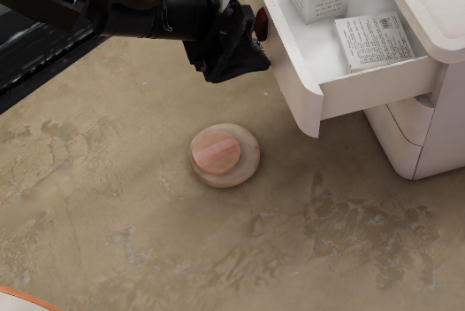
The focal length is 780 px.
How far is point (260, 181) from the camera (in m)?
0.976
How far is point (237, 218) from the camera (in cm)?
94.1
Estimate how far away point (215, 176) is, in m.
0.960
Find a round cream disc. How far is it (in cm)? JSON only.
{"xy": [252, 154], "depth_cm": 98.4}
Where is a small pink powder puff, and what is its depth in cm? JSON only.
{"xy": [213, 159], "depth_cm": 96.6}
